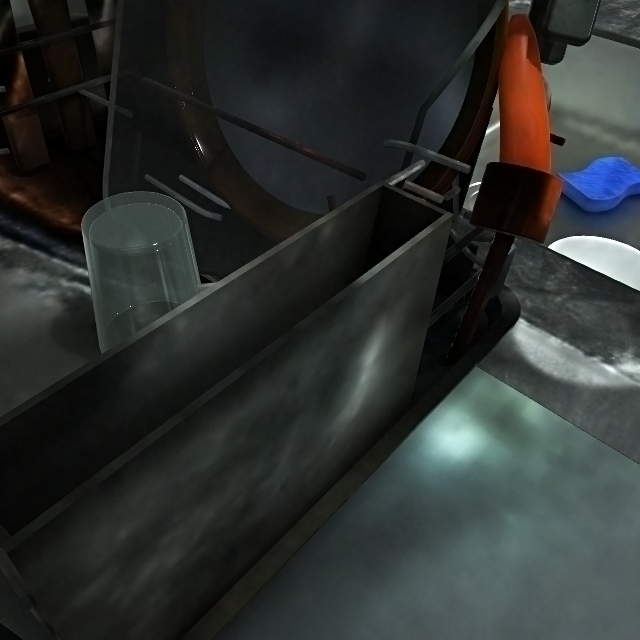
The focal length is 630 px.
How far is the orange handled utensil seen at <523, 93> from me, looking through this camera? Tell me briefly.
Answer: That's 297 mm.
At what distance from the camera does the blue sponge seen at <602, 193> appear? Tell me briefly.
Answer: Close to 800 mm.
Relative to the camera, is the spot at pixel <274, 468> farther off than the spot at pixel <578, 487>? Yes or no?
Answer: No
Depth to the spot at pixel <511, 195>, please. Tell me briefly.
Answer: It's 294 mm away.
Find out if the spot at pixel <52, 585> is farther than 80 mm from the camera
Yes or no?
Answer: Yes
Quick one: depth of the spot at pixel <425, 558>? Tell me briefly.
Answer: I'd estimate 301 mm.
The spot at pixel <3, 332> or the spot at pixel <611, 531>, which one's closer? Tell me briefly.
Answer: The spot at pixel <611, 531>.
